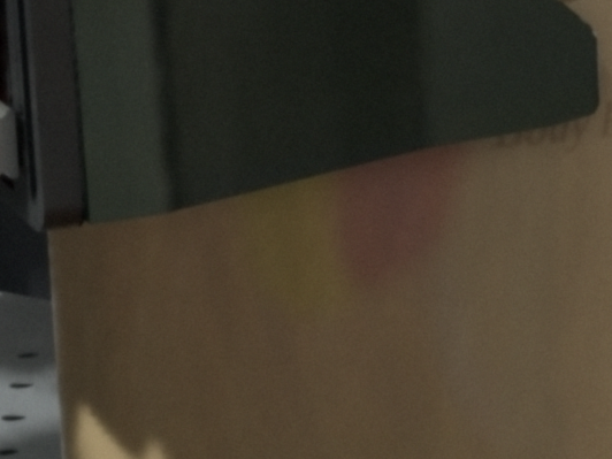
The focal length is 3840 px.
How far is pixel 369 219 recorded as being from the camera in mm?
529

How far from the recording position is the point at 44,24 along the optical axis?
1.574ft

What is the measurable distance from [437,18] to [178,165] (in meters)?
0.05

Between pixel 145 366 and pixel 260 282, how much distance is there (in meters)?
0.02

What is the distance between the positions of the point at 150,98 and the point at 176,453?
0.232 ft

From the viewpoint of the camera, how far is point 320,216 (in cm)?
52.8

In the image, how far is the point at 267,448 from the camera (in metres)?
0.54

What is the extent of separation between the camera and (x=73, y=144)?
0.48 m

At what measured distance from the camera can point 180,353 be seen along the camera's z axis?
21.03 inches

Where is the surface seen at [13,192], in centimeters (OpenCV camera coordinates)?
(-3.8, -0.5, 50.0)

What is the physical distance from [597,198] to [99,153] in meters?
0.09

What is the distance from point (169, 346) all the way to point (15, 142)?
0.182ft

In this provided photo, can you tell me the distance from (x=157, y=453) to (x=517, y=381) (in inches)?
2.03

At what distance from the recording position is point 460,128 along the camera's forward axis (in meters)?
0.52

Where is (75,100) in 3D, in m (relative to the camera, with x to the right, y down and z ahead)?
(-0.029, -0.016, 0.484)

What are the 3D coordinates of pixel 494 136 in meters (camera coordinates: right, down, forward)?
(0.026, -0.013, 0.523)

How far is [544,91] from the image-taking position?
0.53 meters

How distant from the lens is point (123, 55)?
48.4 cm
